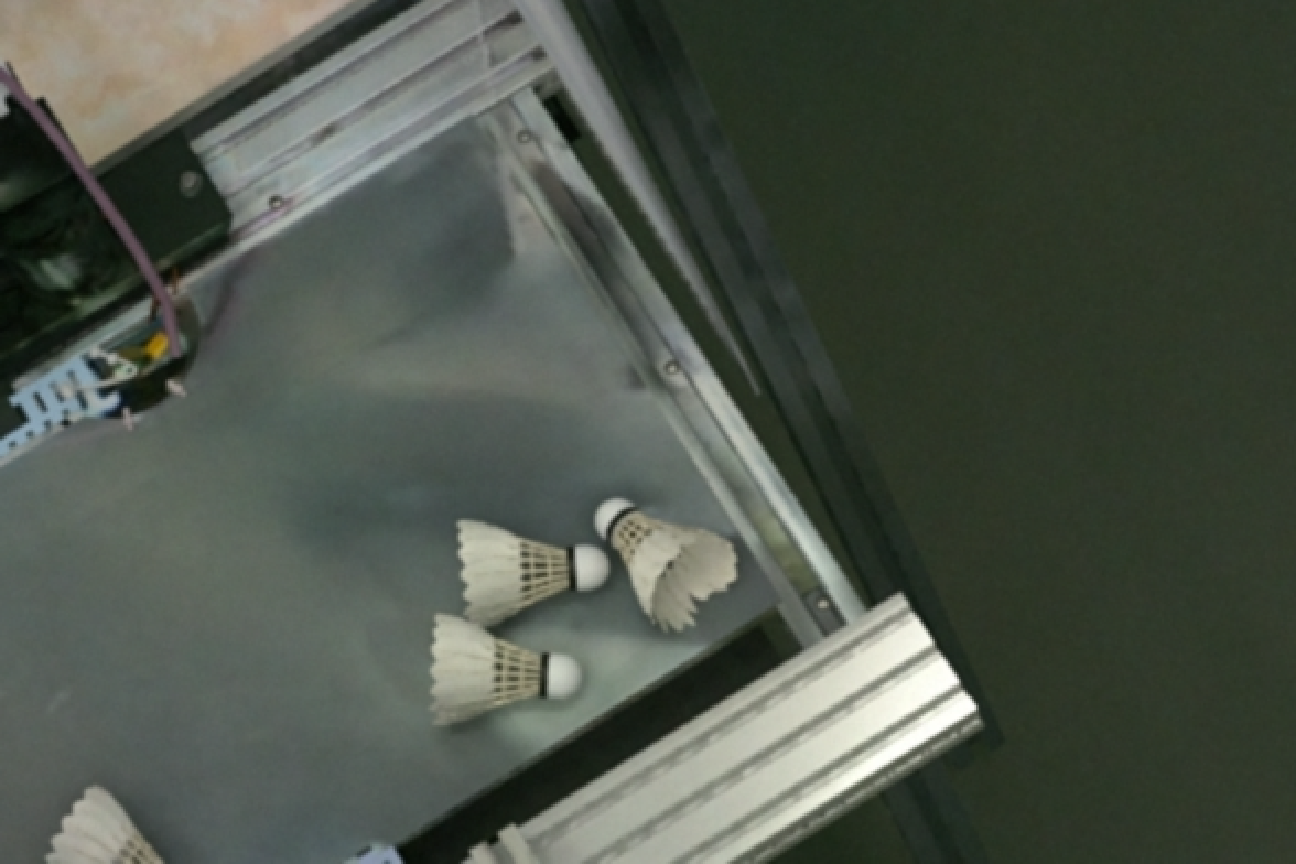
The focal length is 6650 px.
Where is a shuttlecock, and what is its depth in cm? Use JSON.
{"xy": [499, 569], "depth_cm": 389.7}
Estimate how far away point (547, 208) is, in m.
4.052
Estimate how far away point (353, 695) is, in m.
3.934
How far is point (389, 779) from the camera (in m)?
3.907
